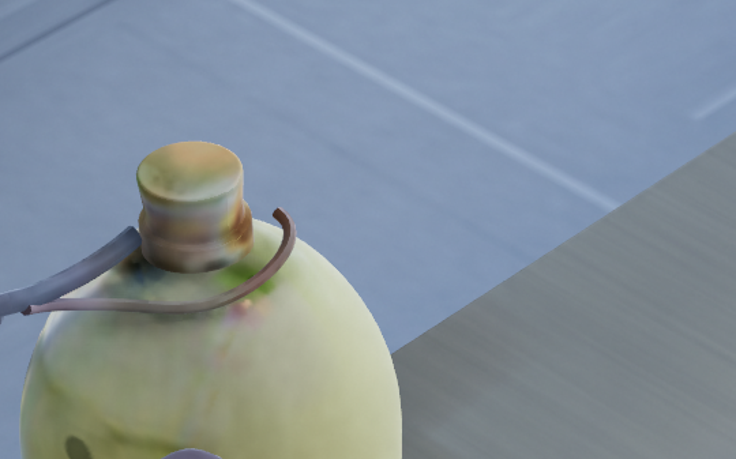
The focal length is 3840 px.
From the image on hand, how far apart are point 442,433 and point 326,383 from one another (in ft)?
1.256

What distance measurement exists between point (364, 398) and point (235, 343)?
1.84 inches

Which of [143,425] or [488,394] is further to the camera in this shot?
[488,394]

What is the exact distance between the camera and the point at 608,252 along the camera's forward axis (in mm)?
1554

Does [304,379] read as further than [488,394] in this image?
No

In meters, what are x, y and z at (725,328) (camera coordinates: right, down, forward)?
(0.141, 0.039, 1.512)

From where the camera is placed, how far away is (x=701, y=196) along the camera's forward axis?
62.29 inches

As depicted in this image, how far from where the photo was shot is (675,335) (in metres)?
1.510

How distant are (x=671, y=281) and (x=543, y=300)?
0.172 feet

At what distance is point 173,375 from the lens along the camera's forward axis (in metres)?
1.076

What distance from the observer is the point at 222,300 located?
3.522 feet

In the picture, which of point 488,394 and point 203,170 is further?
point 488,394

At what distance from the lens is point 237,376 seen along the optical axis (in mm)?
1075

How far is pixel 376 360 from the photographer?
1.109 meters

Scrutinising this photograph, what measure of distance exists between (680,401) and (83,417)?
43.6cm

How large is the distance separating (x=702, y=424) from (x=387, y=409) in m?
0.374

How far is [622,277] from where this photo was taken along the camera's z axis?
5.055 ft

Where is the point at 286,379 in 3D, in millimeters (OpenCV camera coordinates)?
(-23, 42, 1080)

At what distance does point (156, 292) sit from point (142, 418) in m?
0.036

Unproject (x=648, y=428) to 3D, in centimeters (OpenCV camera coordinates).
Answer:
(10.7, 7.6, 146.5)

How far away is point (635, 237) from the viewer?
1561 millimetres
